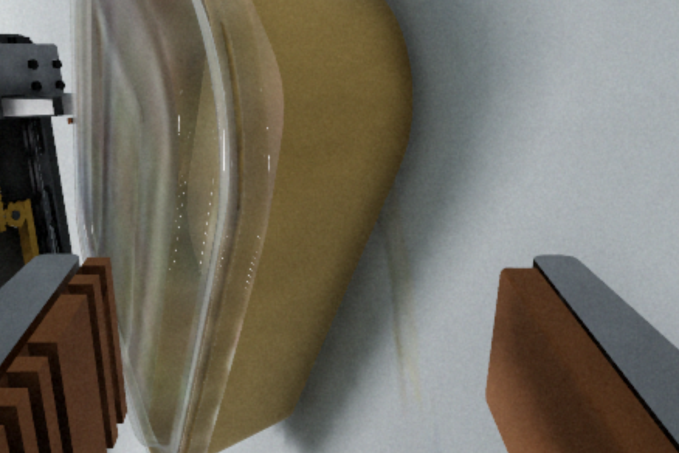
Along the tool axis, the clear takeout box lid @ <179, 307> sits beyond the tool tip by nine centimetres.
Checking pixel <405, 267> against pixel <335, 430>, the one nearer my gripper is pixel <405, 267>.
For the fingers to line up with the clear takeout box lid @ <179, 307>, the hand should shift three centimetres left.
